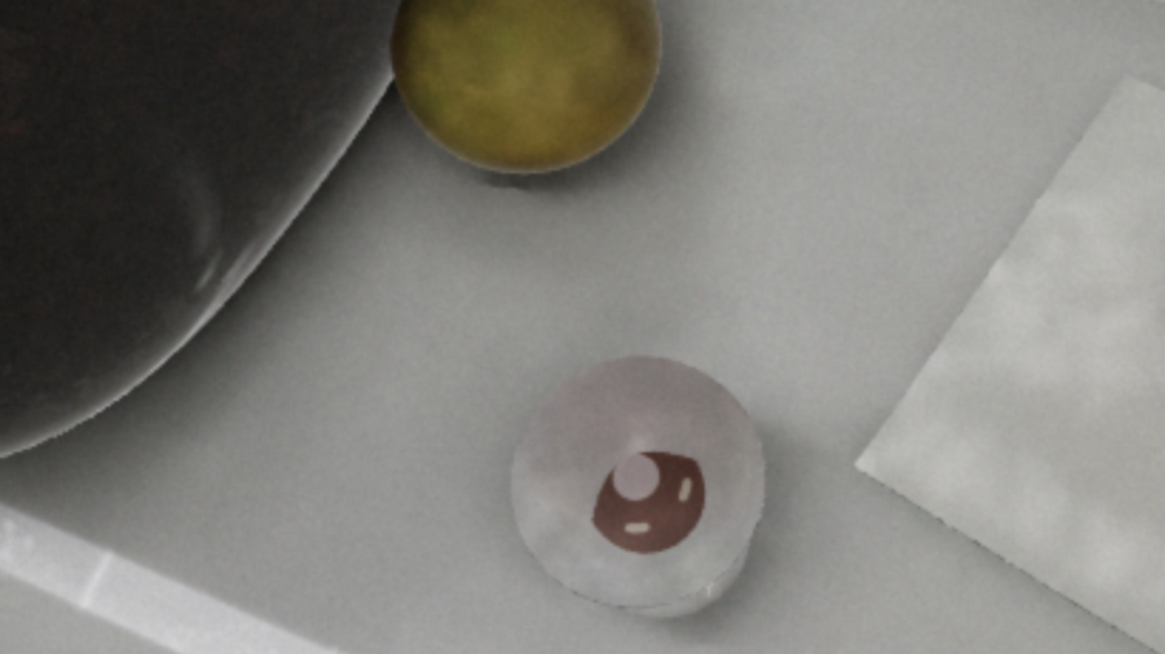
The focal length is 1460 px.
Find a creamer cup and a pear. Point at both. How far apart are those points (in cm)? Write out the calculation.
Creamer cup: at (672, 487), depth ≈ 28.1 cm
Pear: at (515, 92), depth ≈ 32.1 cm
Offset in the image plane ≈ 8.6 cm
Depth offset = 32.1 − 28.1 = 4.0 cm
Total distance = √(offset in the image plane² + depth offset²) = √(8.6² + 4.0²) = 9.5 cm
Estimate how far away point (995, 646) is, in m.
0.30
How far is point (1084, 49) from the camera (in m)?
0.35
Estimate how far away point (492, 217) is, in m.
0.37
